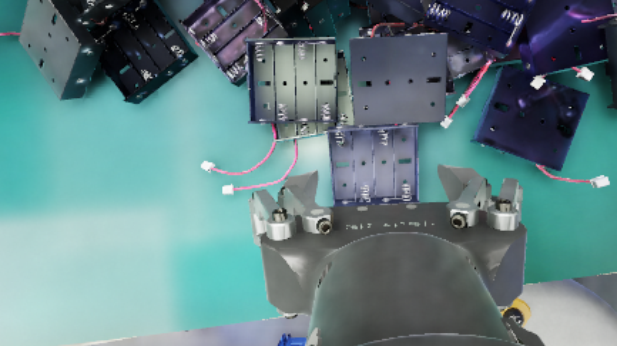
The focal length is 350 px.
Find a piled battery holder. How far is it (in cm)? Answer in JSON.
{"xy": [157, 63], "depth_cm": 27.3}
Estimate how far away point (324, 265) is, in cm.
10.0
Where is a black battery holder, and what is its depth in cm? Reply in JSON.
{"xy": [375, 181], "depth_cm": 25.7}
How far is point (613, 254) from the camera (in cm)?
25.6
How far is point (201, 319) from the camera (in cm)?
27.2
